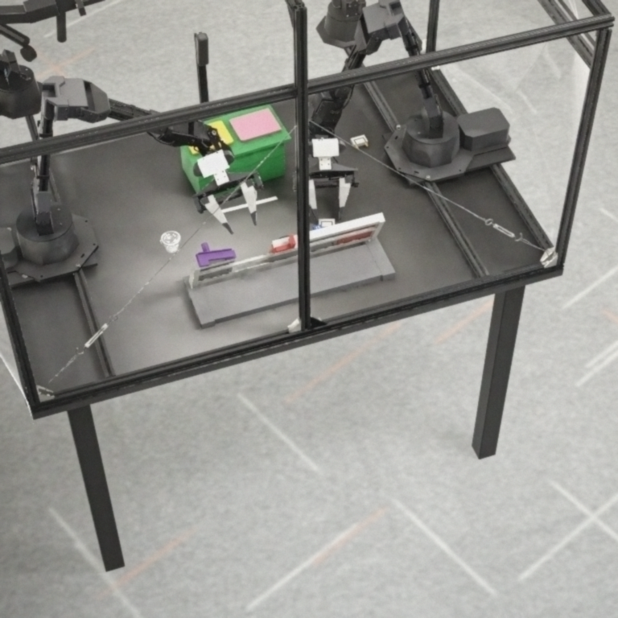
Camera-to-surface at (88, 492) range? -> 3.0 meters
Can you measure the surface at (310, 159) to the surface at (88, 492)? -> 0.9 meters
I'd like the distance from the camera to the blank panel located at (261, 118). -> 3.1 meters
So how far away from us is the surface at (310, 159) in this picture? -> 3.2 meters
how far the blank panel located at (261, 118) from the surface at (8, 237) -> 0.6 meters
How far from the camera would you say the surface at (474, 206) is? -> 3.1 meters
